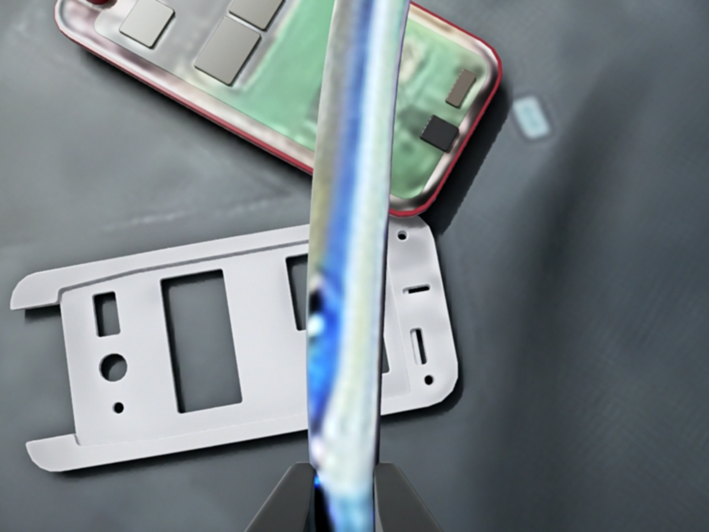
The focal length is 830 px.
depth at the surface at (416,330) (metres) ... 0.21
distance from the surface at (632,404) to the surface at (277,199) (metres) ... 0.10
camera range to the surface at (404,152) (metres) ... 0.21
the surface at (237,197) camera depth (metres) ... 0.21
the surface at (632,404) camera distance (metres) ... 0.21
